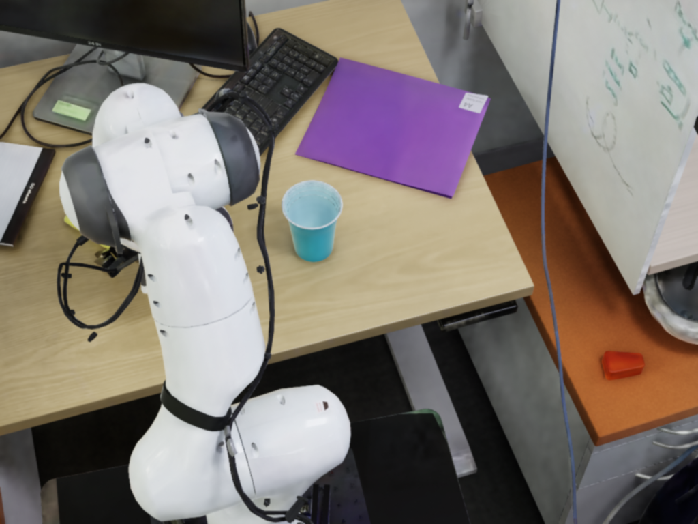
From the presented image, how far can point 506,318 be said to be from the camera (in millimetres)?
2398

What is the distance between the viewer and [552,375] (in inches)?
87.18

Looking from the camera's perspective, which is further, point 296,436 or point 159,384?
point 159,384

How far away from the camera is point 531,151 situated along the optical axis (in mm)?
3028

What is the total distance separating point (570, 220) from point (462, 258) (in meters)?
0.402

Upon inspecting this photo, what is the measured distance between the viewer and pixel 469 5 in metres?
2.396

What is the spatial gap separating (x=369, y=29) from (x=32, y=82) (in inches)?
24.88

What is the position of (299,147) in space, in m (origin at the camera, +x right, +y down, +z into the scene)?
(-0.087, -0.200, 2.116)

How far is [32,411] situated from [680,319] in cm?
107.7

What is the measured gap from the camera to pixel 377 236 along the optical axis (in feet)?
6.604

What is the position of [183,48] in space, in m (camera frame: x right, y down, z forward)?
(-0.272, -0.351, 1.980)

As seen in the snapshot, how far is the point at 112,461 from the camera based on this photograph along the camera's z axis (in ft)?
8.578

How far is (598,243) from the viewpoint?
7.459ft

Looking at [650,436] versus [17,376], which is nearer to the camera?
[17,376]

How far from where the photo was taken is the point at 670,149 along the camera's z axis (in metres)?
1.791

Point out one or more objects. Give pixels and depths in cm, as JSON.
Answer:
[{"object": "blue cup", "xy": [319, 199], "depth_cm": 195.5}, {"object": "black cable", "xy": [25, 102], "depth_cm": 216.2}, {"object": "small red block", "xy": [624, 366], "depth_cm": 209.1}, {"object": "green sticky note", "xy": [73, 112], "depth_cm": 214.9}, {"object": "purple folder", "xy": [350, 126], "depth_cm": 213.9}]

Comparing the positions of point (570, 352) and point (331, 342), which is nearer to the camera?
point (331, 342)

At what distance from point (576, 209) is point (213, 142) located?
3.896 ft
